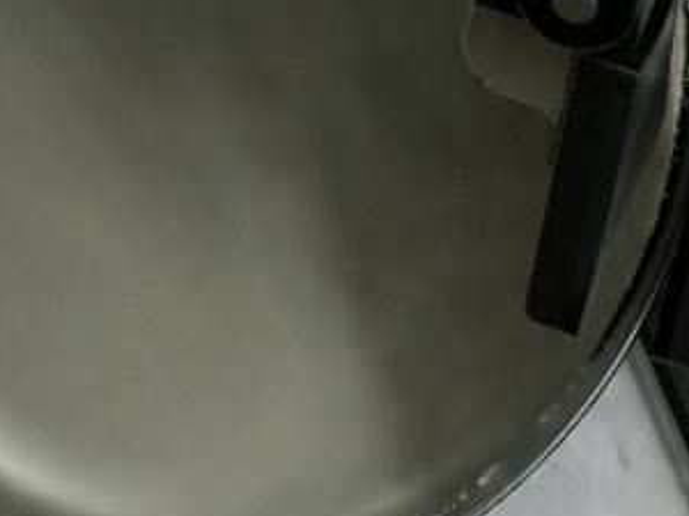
The depth at the spot at <412, 443> is 0.430 m.
From the look of it, the spot at <256, 276> is 0.435 m from the camera.
From the look of it, the spot at <219, 216> is 0.437 m from the camera.
The distance between the camera and the spot at <341, 365> comes out to 0.433 m.
In camera coordinates, the spot at <336, 33> has a depth of 0.437 m.
The spot at <501, 127> lies at roughly 0.433 m from the camera.
Looking through the camera, the spot at <582, 505> is about 1.234 m away.
